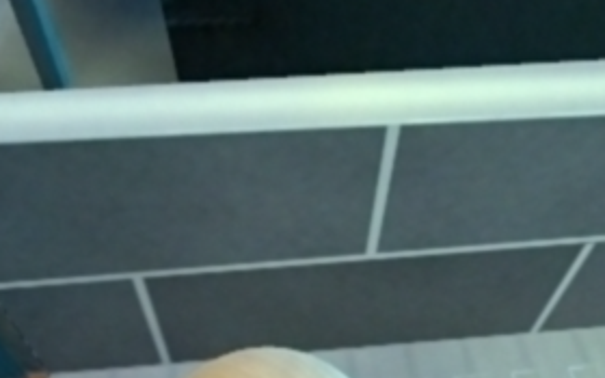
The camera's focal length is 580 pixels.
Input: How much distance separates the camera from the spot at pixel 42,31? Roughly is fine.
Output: 39 in
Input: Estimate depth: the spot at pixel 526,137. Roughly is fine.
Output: 5 in
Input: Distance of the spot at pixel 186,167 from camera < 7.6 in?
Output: yes
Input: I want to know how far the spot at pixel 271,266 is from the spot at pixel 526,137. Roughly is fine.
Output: 3 in
